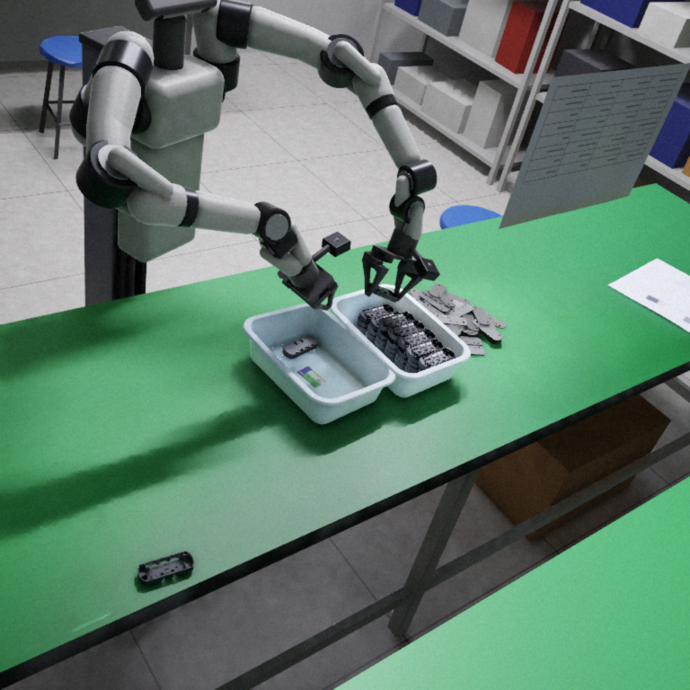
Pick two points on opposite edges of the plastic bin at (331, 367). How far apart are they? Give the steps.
True size ≈ 28.0 cm
Edge pixels: (269, 312), (363, 406)
Size in pixels = √((363 − 269)² + (406 − 312)²) = 133 px
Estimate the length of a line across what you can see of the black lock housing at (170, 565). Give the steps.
True size ≈ 8.8 cm
Edge pixels: (137, 576), (194, 559)
Size in pixels = √((194 − 137)² + (576 − 559)²) = 59 px
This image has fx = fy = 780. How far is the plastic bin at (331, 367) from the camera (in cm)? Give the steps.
Distance = focal length × true size / size in pixels = 780 × 28.0 / 133 = 164.2 cm
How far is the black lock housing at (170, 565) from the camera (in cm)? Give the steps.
Distance = focal length × true size / size in pixels = 780 × 8.8 / 59 = 116.3 cm
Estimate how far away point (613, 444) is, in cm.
230.0
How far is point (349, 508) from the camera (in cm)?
136.3
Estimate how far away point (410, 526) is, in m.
2.325
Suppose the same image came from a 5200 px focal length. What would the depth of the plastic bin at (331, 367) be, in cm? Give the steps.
Distance = focal length × true size / size in pixels = 5200 × 28.0 / 133 = 1094.7 cm
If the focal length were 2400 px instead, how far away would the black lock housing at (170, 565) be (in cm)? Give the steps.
Distance = focal length × true size / size in pixels = 2400 × 8.8 / 59 = 358.0 cm
